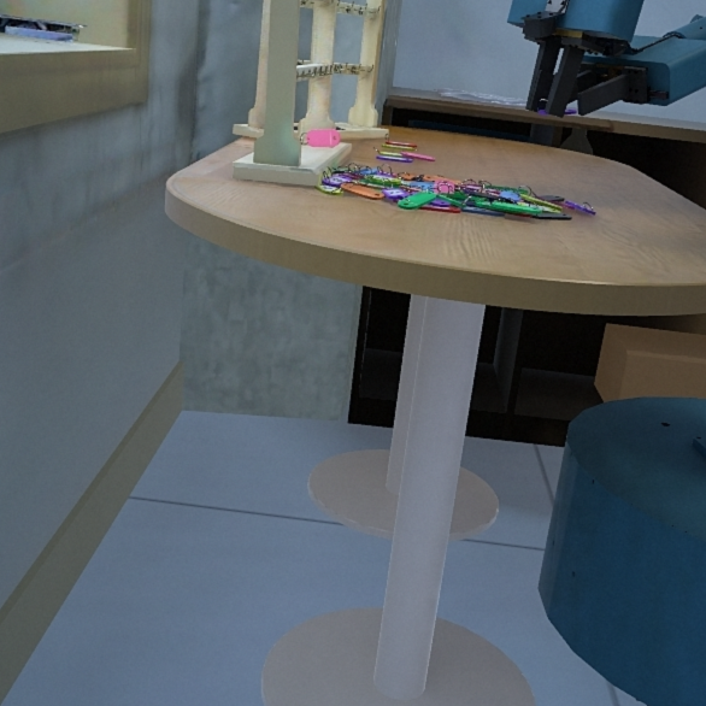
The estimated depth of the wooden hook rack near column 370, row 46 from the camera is 157.2 cm.
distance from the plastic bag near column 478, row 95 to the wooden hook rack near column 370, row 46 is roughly 41.3 cm
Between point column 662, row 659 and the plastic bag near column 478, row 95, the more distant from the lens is the plastic bag near column 478, row 95.
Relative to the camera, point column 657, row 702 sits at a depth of 114.2 cm.
